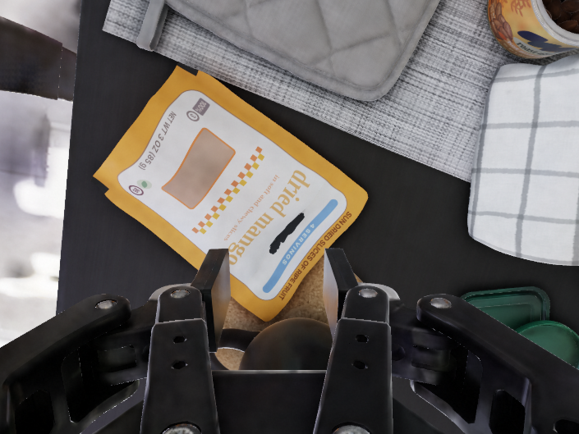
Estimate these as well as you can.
### Give the depth of the open orange container at <542, 37> relative to the camera. I need it in meters.
0.302

### Any idea how far the dried mango package at <189, 189> is from the surface at <197, 55> (meters)?
0.112

### If I'm looking through this camera, how far away is the surface at <323, 101> (meters)?
0.355

### Check: the dried mango package at <189, 189> nearer than 0.21 m to camera?
No.

### The surface at <249, 237> is how far from the camera (meters)?
0.358

### Depth reading at the surface at <530, 368> (meters)?
0.085

### Is the separation between the surface at <197, 55> and the camera under 0.66 m?
Yes.

### distance camera the surface at <425, 57>
I need it in meters.
0.350

